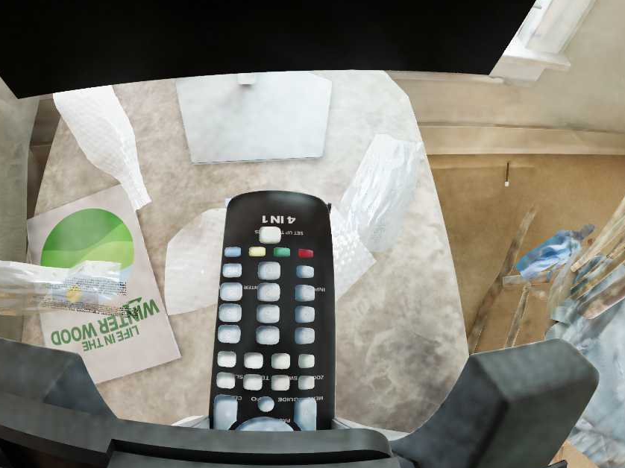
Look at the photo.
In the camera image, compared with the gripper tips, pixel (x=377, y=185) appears higher.
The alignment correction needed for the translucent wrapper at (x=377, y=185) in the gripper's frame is 12.8 cm to the right and 1.6 cm up.
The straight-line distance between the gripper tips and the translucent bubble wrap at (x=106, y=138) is 41.5 cm.
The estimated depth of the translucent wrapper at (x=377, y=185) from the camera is 44.6 cm.
